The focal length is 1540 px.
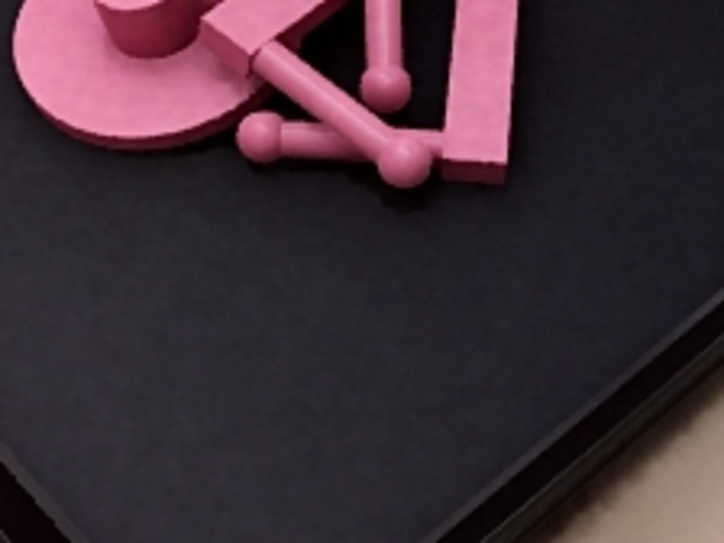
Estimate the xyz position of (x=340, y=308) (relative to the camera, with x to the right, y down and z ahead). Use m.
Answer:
(-0.005, 0.008, 0.364)

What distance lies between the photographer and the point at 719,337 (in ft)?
1.122

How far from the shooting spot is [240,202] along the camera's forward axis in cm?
38.5

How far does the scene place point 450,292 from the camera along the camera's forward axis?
1.199 ft

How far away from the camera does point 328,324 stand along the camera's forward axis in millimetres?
362

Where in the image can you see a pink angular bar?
(273, 17)

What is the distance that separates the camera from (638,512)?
33.3cm

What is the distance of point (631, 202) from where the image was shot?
0.380 m

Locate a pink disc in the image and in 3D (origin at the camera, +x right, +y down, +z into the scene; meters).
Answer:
(137,1), at (-0.054, -0.066, 0.385)

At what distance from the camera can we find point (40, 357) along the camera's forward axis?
360 millimetres

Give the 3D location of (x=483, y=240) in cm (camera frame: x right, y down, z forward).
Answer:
(2.9, -0.7, 37.4)

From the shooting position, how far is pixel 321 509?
0.333m

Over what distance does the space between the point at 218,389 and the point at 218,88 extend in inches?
3.26
